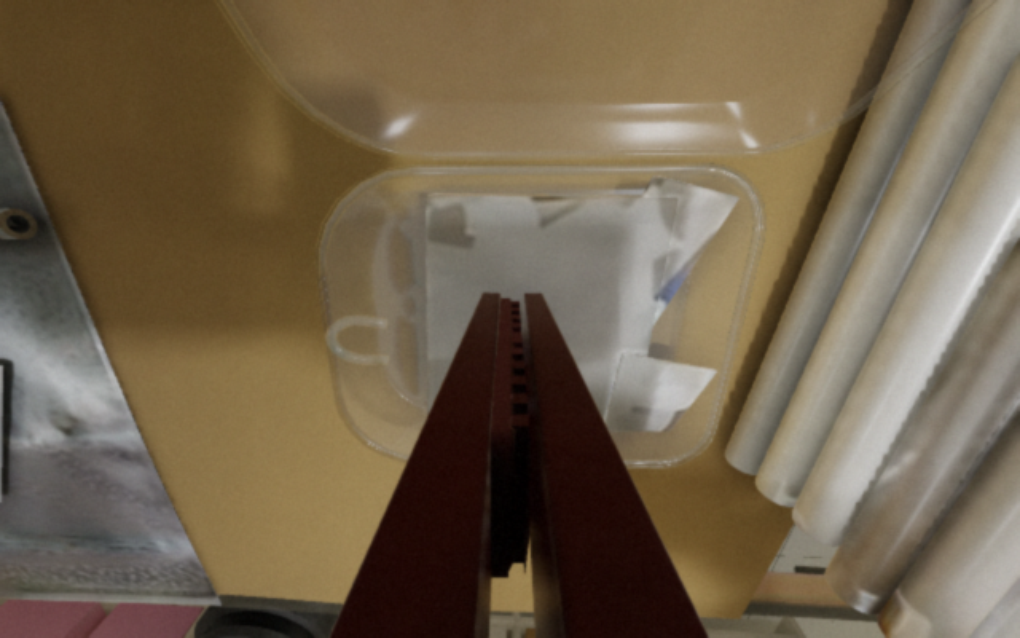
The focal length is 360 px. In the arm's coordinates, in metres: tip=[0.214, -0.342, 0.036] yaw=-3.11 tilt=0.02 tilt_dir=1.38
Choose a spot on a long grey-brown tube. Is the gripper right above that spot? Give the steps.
Long grey-brown tube: pixel (979, 364)
Where the gripper would land: (511, 287)
Error right in the image ~ 0.117 m
Error up in the image ~ -0.009 m
Image right, in the arm's axes = (cos(yaw), sin(yaw)) = (cos(-3.11), sin(-3.11)) = (-1.000, -0.032)
Image up, in the arm's axes = (-sin(yaw), cos(yaw)) = (0.032, -1.000)
Move = error right * image right + error up * image up = 0.117 * (-1.000, -0.032) + (-0.009) * (0.032, -1.000) = (-0.117, 0.005) m
Target = tip + move = (0.214, -0.342) + (-0.117, 0.005) = (0.097, -0.337) m
Length of the move = sqrt((-0.117)**2 + 0.005**2) = 0.117 m
Lined up (within 0.02 m)? 0.117 >= 0.02, so no
